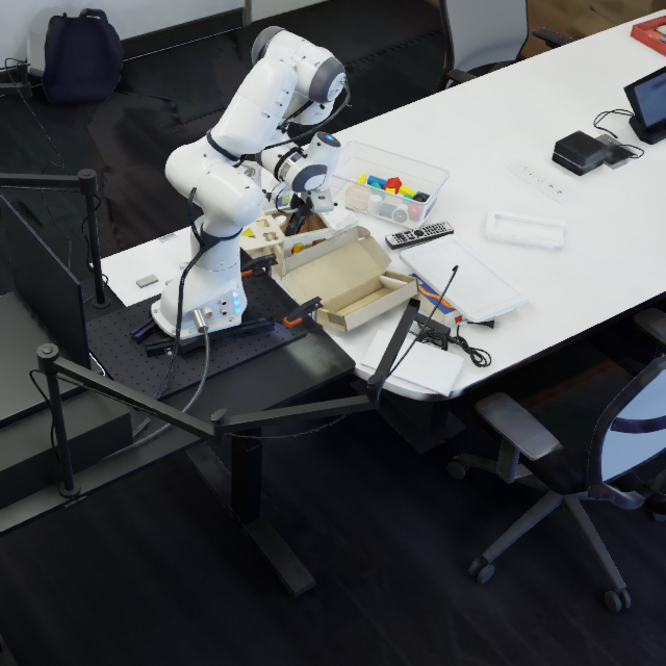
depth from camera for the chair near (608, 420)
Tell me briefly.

2.65 meters.

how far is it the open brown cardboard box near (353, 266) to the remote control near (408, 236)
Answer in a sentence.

They're about 0.25 meters apart.

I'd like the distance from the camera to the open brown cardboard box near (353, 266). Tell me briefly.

Somewhere near 2.95 meters.

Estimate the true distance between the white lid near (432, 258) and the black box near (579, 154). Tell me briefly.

About 0.72 meters apart.

